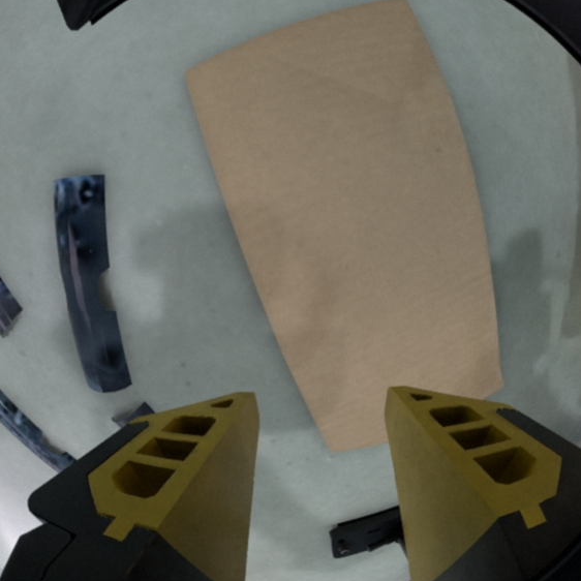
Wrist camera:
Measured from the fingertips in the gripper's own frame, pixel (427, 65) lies 6.1 centimeters right, 13.1 centimeters up and 9.7 centimeters forward.
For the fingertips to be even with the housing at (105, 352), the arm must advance 4.4 centimeters.
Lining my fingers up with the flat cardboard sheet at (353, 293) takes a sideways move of 1.9 centimeters right.
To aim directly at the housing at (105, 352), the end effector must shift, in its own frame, down.
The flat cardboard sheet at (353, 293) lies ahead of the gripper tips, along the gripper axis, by 7.7 centimeters.
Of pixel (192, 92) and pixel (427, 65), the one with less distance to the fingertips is pixel (192, 92).
